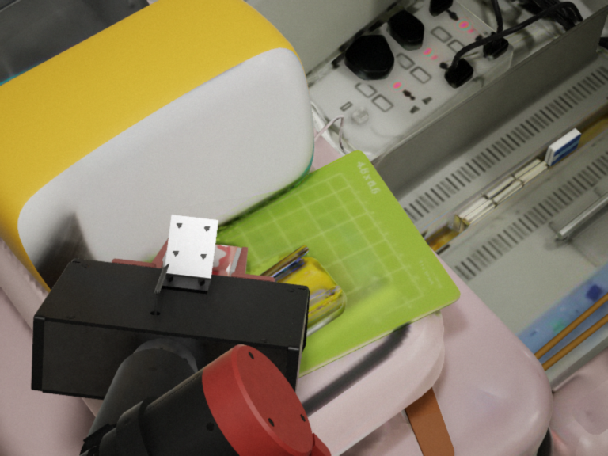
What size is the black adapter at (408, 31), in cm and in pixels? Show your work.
Physical size ≈ 4.6 cm
Edge pixels: (392, 15), (422, 45)
Size in pixels = √((422 - 392)² + (45 - 15)²) = 42 px
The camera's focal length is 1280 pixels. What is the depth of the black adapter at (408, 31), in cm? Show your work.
Distance = focal length · physical size / size in pixels = 1280 · 4.6 / 42 = 140.2 cm
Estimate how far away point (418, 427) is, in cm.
92.9
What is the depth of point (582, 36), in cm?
127.8
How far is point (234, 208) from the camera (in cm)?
87.1
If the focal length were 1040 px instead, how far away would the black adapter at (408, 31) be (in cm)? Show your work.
Distance = focal length · physical size / size in pixels = 1040 · 4.6 / 42 = 113.9 cm
